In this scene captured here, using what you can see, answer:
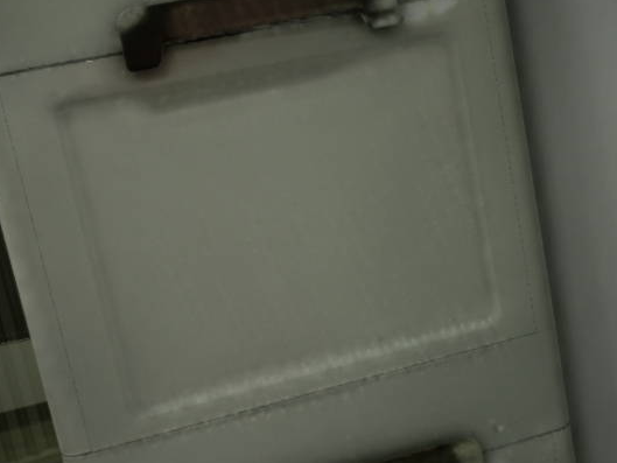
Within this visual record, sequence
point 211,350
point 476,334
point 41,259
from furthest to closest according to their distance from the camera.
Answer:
point 476,334 → point 211,350 → point 41,259

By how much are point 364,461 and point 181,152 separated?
8.04 inches

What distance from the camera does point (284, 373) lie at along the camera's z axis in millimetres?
394

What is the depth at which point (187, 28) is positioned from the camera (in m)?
0.360

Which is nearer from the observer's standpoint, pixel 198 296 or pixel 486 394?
pixel 198 296

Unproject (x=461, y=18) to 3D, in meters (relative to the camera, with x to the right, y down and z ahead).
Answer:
(0.084, -0.118, 0.395)

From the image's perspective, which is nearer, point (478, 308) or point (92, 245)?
point (92, 245)

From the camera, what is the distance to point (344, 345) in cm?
40.0

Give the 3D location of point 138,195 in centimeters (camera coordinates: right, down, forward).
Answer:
(-9.0, -1.9, 37.0)

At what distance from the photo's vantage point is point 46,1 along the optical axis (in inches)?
13.79

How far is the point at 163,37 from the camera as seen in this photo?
1.176 feet

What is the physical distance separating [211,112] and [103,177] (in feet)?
0.217

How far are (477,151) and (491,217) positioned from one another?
39 millimetres

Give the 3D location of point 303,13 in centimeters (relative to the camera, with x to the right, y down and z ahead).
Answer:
(-0.3, -11.4, 37.0)

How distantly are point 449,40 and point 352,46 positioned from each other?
5.6 centimetres

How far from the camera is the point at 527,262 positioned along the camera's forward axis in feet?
1.366

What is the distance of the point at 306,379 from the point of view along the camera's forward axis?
0.395m

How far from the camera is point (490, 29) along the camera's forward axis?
39.9 centimetres

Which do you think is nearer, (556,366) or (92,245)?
(92,245)

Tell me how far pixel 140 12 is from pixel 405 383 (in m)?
0.248

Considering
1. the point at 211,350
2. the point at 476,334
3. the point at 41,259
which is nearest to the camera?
the point at 41,259

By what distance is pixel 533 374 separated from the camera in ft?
1.390

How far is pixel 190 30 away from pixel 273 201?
0.098 m
